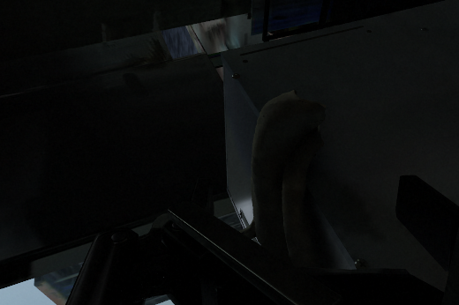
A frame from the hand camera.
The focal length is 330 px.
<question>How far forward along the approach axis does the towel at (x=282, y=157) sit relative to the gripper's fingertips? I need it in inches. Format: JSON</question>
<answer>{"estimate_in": 2.9}</answer>
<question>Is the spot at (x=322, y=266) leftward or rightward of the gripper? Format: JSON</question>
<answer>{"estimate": "right"}</answer>
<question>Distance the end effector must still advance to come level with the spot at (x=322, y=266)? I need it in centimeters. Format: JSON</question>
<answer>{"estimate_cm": 5.4}</answer>
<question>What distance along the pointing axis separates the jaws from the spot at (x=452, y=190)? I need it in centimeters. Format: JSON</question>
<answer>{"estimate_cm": 5.6}</answer>
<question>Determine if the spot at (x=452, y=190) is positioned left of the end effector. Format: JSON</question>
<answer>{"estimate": false}</answer>
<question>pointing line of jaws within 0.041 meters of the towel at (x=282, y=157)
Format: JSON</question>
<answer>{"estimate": true}</answer>
